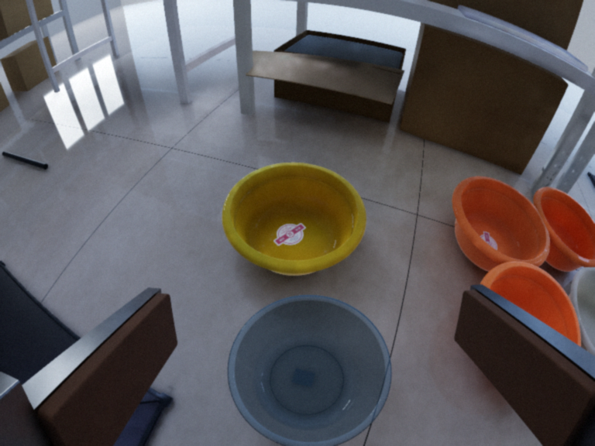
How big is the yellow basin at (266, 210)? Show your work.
Physical size ~ 29.5 cm
Edge pixels: (221, 219), (366, 219)
Apparent size = 366 - 221 = 145 px
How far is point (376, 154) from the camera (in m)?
0.954
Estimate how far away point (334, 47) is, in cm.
113.3
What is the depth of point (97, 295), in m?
0.595
